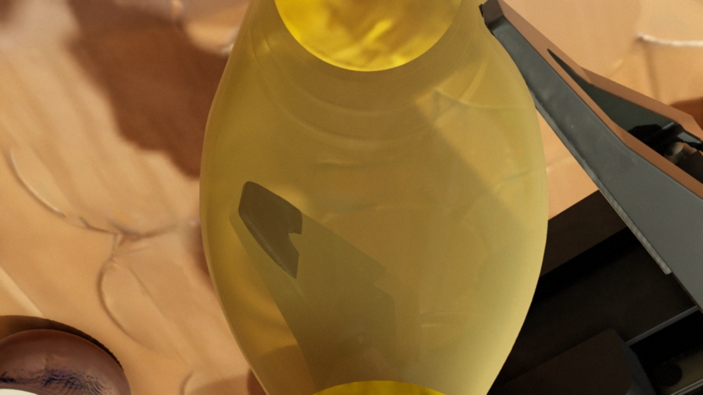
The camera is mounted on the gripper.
How far would I have to move to get from the surface at (559,260) to the surface at (690,343) in a straight line?
Answer: ~3.8cm
By what amount is the surface at (660,352) deeper than the surface at (693,223)?
Answer: Depth difference is 4.1cm.
Compute the depth of the surface at (669,328) in camera coordinates.
Answer: The surface at (669,328) sits about 19.2cm away.
